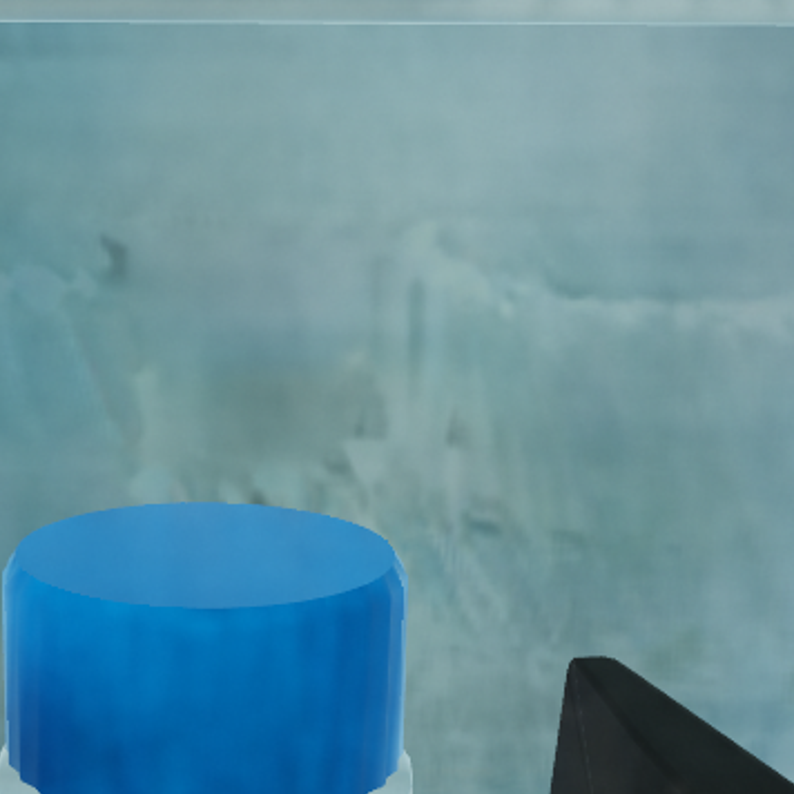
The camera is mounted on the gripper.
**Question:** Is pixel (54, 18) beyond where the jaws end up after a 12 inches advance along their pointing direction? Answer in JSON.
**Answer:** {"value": false}

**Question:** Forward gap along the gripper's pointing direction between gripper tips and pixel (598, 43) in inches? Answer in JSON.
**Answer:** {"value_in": 14}

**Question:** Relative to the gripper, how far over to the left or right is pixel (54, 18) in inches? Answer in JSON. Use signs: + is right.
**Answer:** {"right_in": -1}

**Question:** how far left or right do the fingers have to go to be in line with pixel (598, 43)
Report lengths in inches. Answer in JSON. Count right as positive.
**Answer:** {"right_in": 4}

